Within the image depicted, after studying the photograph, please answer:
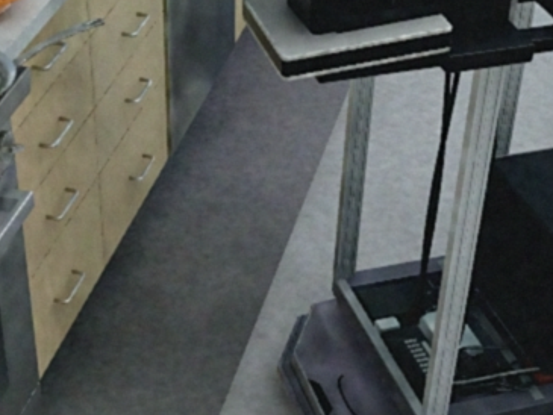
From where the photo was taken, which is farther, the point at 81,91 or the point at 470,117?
the point at 81,91

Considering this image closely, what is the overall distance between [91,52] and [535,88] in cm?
158.8

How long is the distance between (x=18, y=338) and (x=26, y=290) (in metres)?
0.08

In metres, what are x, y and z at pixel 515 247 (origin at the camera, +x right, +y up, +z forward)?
(0.432, -0.073, 2.359)

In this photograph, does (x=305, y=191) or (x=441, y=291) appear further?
(x=305, y=191)

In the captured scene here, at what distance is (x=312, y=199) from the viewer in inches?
123.75

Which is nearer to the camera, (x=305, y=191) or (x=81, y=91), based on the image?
(x=81, y=91)

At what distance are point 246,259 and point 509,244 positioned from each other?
0.74 meters

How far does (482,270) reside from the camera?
2.50m

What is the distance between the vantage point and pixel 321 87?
3603mm

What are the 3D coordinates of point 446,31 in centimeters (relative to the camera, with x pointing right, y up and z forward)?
(20.8, 21.7, 160.3)

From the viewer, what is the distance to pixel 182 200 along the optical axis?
3.12 metres

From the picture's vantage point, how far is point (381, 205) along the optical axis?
3128 mm

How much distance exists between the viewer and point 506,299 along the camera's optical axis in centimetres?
242.6

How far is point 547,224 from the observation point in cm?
227.9

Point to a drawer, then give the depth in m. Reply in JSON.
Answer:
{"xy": [38, 235], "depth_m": 2.311}

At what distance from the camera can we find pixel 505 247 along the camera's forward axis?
2399 mm

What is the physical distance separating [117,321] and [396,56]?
1.31 meters
